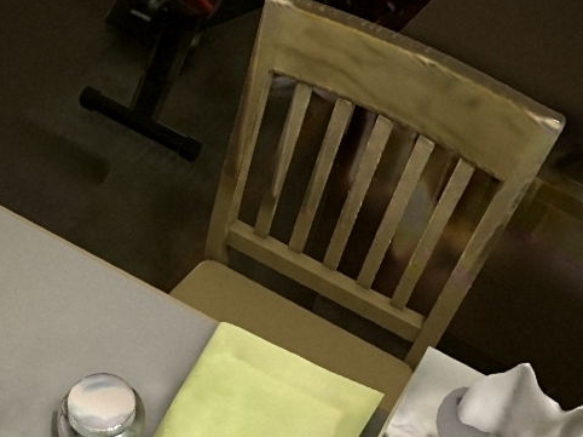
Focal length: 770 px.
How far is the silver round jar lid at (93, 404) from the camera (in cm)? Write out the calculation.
Physical size: about 6.0 cm
Edge pixels: (68, 404), (135, 404)
Size in the image = 135 - 68 = 67 px
Distance from the camera = focal length * physical size / size in the image = 770 * 6.0 / 67 = 69.0 cm
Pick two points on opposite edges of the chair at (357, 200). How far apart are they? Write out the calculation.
Physical size: about 41.1 cm
Edge pixels: (231, 134), (481, 266)
Size in the image = sqrt((481 - 231)^2 + (266 - 134)^2) = 283 px
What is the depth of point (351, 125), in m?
1.334
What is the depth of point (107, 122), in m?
2.160
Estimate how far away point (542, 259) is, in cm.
131.7
